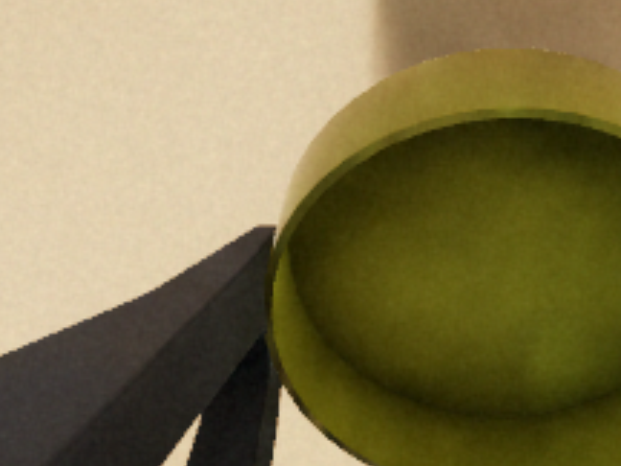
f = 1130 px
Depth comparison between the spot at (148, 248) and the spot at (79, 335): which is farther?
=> The spot at (148, 248)
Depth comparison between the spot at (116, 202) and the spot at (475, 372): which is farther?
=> The spot at (116, 202)
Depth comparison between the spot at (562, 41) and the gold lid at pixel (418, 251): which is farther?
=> The spot at (562, 41)
